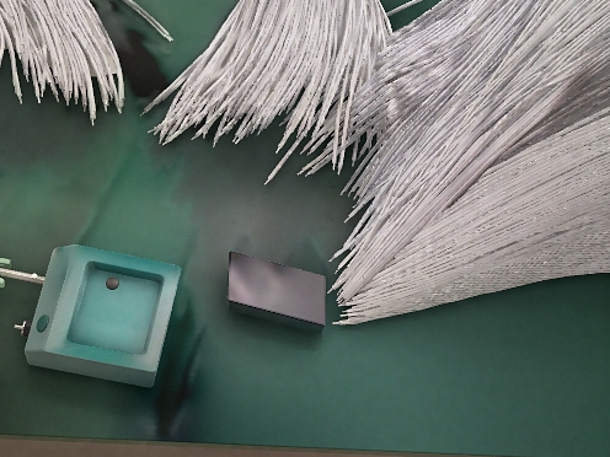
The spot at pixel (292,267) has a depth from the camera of 101.5 centimetres.
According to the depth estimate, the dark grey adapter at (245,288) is 95.9 centimetres from the camera.
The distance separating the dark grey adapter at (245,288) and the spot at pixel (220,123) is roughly 16.7 centimetres.
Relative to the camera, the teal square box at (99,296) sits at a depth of 91.8 centimetres.
